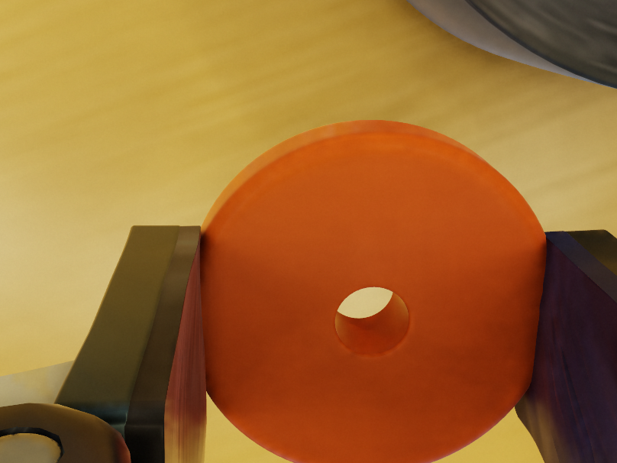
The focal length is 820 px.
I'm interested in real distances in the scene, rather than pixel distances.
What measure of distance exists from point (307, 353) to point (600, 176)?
11.7 cm

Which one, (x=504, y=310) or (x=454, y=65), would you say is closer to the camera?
(x=504, y=310)

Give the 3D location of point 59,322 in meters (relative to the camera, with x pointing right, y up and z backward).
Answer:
(-0.056, -0.020, -0.179)

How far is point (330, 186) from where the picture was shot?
77 millimetres

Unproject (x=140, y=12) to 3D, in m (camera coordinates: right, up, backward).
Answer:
(-0.033, 0.044, -0.161)

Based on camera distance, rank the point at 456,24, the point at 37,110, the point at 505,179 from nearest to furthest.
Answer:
the point at 505,179, the point at 456,24, the point at 37,110

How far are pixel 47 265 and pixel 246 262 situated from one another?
0.356ft

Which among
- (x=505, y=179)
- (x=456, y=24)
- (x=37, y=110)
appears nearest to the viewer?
(x=505, y=179)

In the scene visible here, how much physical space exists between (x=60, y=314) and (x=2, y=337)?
0.015 meters

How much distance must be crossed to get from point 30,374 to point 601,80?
97mm

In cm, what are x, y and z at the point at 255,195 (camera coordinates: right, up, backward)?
(-0.5, 0.3, -7.7)

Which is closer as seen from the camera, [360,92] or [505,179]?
[505,179]

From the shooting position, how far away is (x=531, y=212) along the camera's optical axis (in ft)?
0.265

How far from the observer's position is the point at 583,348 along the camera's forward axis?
74 millimetres

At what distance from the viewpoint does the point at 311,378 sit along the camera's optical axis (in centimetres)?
8.4

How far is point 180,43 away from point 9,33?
1.35 inches

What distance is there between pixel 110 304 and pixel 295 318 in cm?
2.5

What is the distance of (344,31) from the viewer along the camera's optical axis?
0.543 ft

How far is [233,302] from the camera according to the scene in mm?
81

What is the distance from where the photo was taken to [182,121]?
0.168 meters

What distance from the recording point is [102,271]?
17.6 cm

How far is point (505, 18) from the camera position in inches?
4.74

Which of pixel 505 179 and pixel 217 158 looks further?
pixel 217 158
